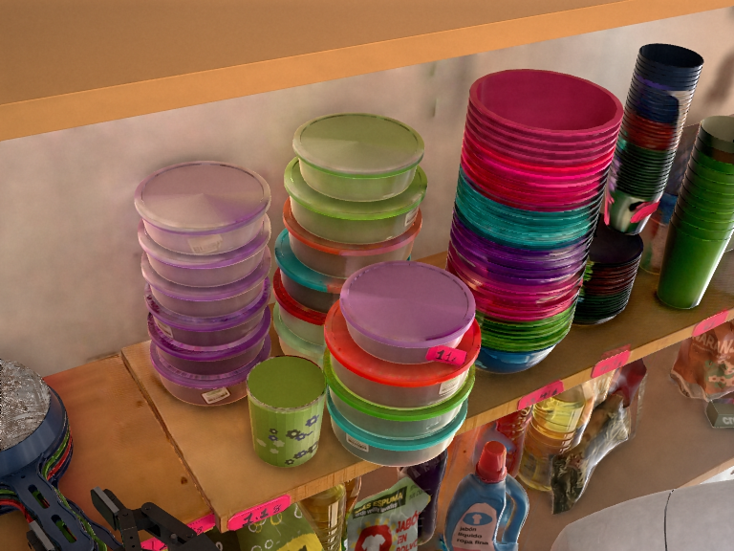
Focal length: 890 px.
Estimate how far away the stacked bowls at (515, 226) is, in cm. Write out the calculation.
True span ≈ 32.9 cm
Opposite edges: (481, 370), (553, 71)
Span in pixels = √((553 - 481)² + (370 - 71)²) = 308 px
Depth = focal length · true span / span in pixels = 890 · 32.9 / 308 = 95.1 cm
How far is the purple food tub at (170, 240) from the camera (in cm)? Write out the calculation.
True span ≈ 10.1 cm
Opposite edges: (151, 238), (257, 233)
Span in pixels = √((257 - 151)² + (238 - 233)²) = 106 px
Depth = focal length · true span / span in pixels = 890 · 10.1 / 106 = 84.8 cm
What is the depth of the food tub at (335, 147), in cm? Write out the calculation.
True span ≈ 12.4 cm
Opposite edges: (298, 156), (423, 156)
Span in pixels = 423 - 298 = 125 px
Depth = focal length · true span / span in pixels = 890 · 12.4 / 125 = 88.3 cm
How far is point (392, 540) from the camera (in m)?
1.18
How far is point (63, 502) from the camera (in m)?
0.81
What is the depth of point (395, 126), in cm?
93.6
